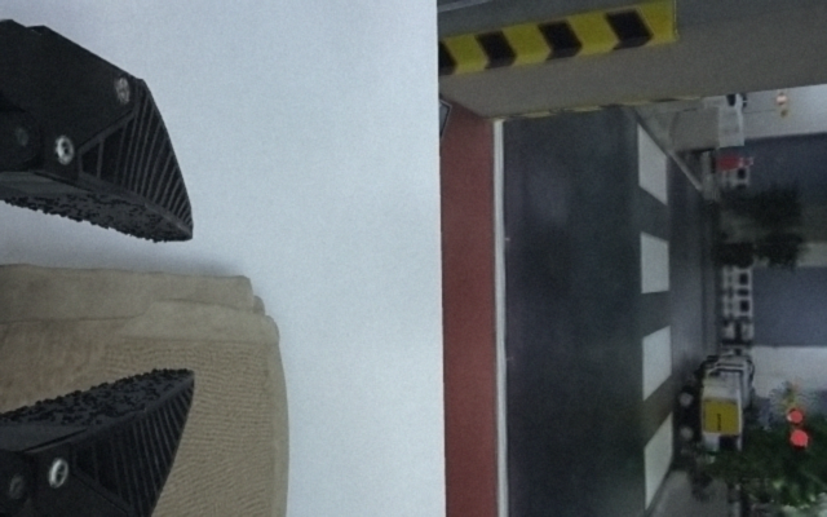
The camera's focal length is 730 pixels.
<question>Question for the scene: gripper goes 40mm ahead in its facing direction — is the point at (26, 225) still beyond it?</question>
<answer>no</answer>
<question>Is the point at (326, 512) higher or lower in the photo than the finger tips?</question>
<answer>lower</answer>
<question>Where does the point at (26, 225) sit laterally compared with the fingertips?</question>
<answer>left by 65mm</answer>
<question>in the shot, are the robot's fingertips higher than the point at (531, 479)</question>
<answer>yes</answer>
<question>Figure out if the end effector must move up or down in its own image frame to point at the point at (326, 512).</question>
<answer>down</answer>
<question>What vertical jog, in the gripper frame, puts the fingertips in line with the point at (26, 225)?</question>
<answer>up by 26mm</answer>
